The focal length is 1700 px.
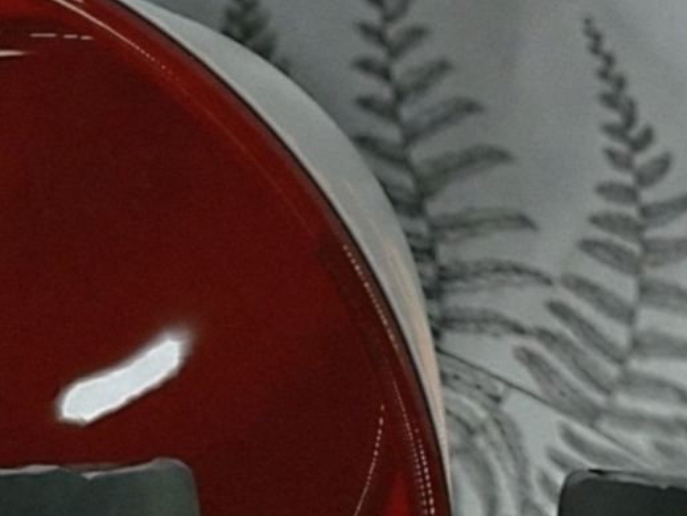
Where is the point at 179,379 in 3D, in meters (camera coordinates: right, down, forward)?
(-0.022, 0.016, 0.226)

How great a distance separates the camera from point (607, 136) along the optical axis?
234 millimetres

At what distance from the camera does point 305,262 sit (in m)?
0.226

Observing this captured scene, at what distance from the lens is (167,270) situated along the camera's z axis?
0.225 metres

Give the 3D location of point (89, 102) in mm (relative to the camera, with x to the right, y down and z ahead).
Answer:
(-33, -20, 225)

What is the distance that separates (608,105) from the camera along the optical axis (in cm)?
23.4

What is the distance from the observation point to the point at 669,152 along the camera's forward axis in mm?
234

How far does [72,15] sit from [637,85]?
0.127m

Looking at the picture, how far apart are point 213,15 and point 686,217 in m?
0.071

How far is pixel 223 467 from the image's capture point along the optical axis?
0.228m

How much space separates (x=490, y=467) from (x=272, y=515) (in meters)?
0.032

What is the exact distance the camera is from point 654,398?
0.237 metres

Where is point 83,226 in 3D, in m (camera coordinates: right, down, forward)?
(-0.034, -0.004, 0.225)

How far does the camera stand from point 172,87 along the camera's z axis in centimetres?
12.2

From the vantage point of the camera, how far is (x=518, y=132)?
9.23 inches
